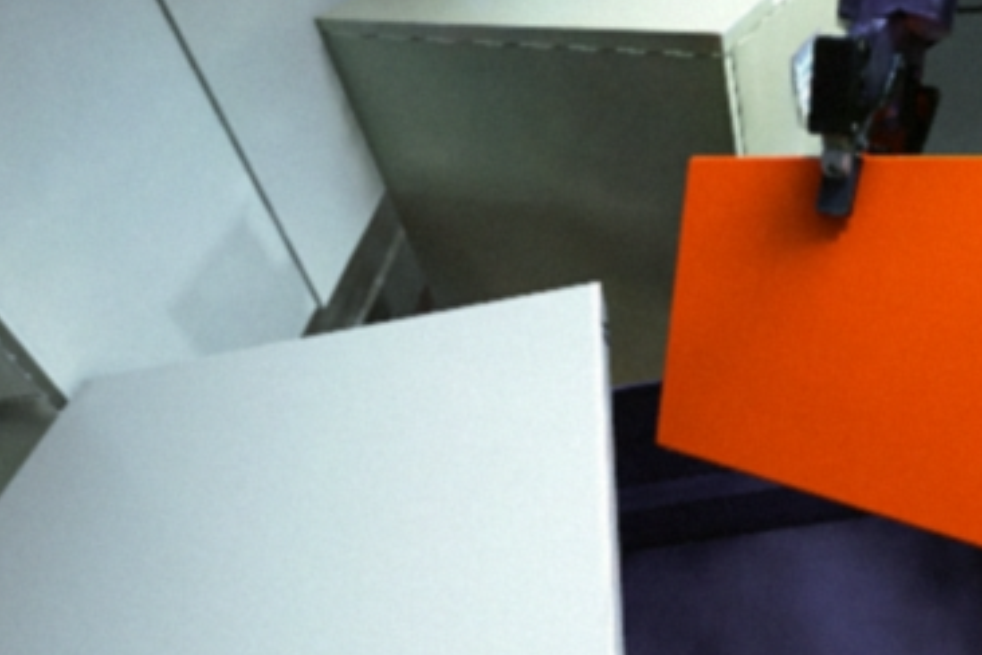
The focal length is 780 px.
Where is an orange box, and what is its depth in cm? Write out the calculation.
Position in the image: (892, 310)
Endpoints: (844, 504), (881, 156)
Size in pixels = √((881 − 844)² + (504 − 156)²) = 350 px
Real size ≈ 21.1 cm
Distance from the camera = focal length × real size / size in pixels = 780 × 21.1 / 350 = 47.0 cm
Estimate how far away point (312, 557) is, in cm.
48.3
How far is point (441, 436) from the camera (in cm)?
54.2
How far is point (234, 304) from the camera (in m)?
0.92
